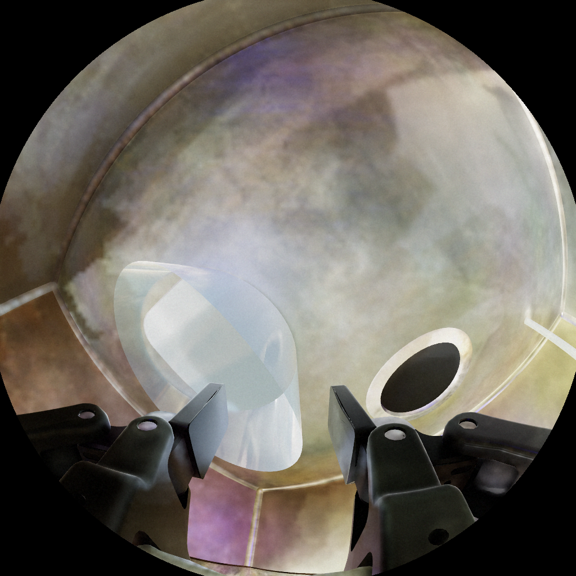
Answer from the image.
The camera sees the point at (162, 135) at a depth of 8.5 centimetres.
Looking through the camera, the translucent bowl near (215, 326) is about 12.1 centimetres away.
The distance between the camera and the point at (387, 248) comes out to 10.2 centimetres.
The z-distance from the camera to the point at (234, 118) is 8.3 centimetres.
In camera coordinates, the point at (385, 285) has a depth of 10.8 centimetres.
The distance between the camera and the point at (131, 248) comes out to 10.8 centimetres.
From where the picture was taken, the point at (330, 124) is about 8.3 centimetres away.
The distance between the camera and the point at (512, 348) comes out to 11.8 centimetres.
